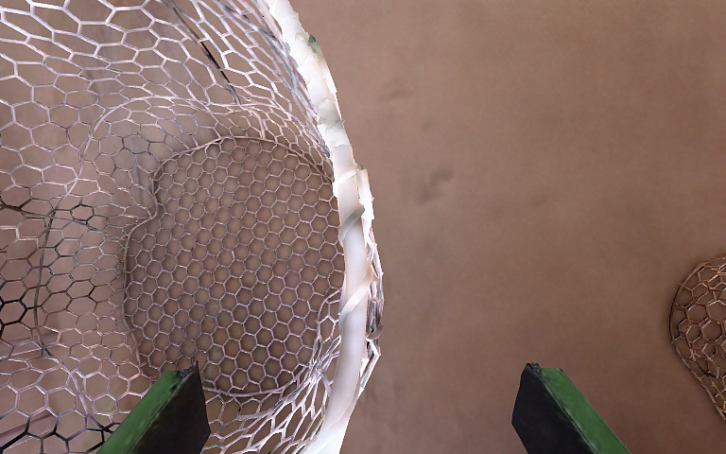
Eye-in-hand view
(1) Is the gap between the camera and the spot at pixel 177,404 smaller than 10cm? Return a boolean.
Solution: true
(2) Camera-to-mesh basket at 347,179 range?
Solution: about 9.6cm
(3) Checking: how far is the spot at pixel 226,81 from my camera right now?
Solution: about 37.1cm
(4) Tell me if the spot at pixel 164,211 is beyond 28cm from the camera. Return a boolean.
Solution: true
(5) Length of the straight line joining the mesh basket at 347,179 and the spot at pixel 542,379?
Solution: about 7.9cm
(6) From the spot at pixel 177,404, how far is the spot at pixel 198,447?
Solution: about 1.8cm
